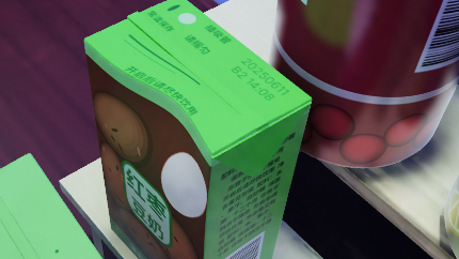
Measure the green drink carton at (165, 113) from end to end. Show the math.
True size ≈ 9.9 cm
Edges: (93, 34), (277, 236)
Size in the image = √((277 − 93)² + (236 − 34)²) = 273 px
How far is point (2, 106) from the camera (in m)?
0.409
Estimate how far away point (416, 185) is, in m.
0.227
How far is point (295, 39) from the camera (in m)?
0.198
